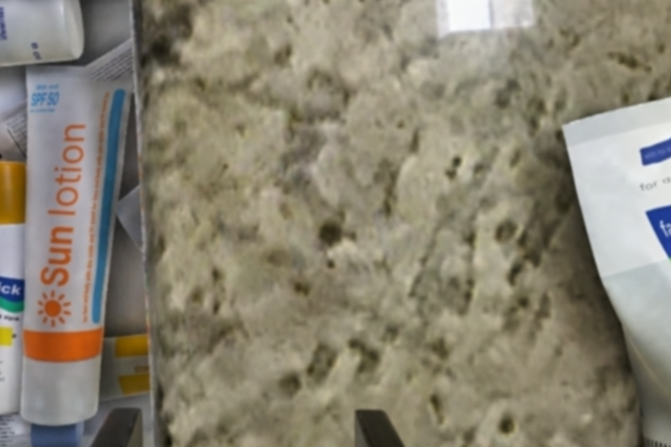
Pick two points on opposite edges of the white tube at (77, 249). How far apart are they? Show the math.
True span ≈ 13.2 cm
Edges: (76, 360), (79, 66)
Span in the image = √((79 − 76)² + (360 − 66)²) = 294 px
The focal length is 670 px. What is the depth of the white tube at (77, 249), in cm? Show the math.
Distance from the camera = focal length × true span ÷ span in the image = 670 × 13.2 ÷ 294 = 30.1 cm
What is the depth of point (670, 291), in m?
0.18
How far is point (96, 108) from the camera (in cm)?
30.8
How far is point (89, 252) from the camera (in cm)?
29.7
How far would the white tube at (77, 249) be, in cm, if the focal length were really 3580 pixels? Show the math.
Distance from the camera = focal length × true span ÷ span in the image = 3580 × 13.2 ÷ 294 = 160.7 cm
